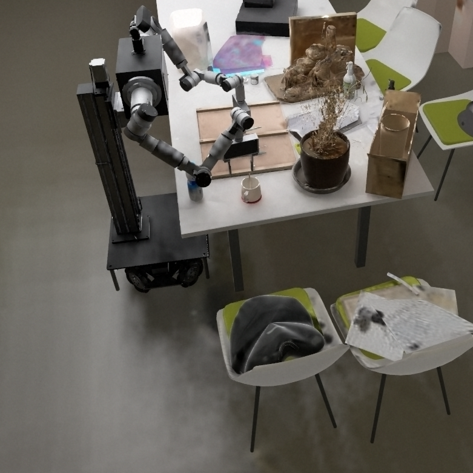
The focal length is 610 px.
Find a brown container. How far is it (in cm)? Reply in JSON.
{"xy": [396, 141], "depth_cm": 269.1}
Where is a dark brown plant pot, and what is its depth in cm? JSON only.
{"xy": [327, 169], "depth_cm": 268.9}
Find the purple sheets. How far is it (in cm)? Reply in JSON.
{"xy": [241, 56], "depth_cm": 370.6}
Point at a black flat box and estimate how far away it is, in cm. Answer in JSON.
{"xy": [257, 19], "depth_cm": 388.1}
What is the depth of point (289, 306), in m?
2.491
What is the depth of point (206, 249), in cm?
307.8
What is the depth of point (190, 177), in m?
2.658
